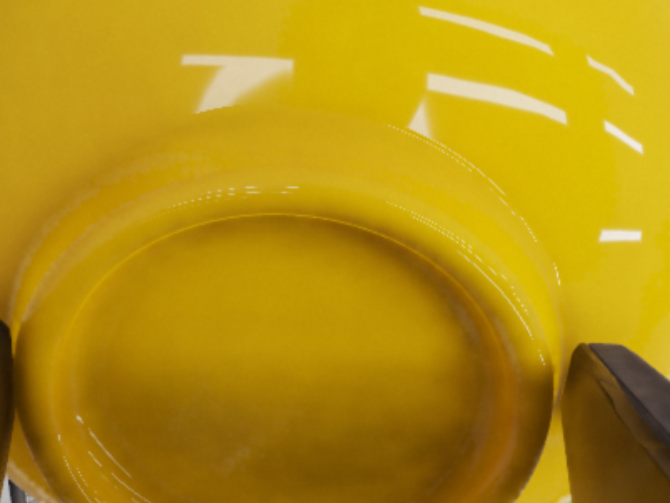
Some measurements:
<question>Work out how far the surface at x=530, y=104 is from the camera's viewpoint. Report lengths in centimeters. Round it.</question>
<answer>14</answer>
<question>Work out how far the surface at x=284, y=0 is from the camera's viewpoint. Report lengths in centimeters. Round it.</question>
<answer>14</answer>
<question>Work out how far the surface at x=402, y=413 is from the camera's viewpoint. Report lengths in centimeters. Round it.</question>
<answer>15</answer>
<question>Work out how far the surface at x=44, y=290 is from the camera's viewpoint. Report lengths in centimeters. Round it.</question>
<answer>14</answer>
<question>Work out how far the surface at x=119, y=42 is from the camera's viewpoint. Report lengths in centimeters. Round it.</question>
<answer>14</answer>
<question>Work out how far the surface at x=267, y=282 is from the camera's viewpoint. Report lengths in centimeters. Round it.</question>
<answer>14</answer>
